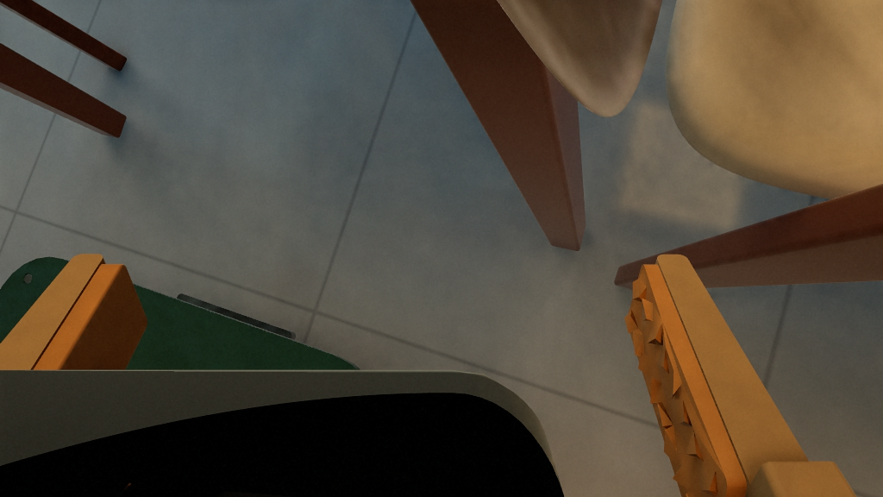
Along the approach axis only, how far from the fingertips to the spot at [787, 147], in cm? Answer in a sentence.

The fingertips would draw level with the spot at [787, 147] after a forward move of 25.6 centimetres.

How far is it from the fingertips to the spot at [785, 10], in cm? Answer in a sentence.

The distance separating the spot at [785, 10] from the fingertips is 38.6 centimetres.

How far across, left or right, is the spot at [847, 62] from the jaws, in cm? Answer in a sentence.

Measured sideways from the fingers, the position of the spot at [847, 62] is 24.1 centimetres right.

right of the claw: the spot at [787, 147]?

Yes

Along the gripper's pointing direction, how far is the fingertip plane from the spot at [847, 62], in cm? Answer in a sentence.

Looking down the gripper's axis, the fingertips are behind the spot at [847, 62] by 28.3 centimetres.

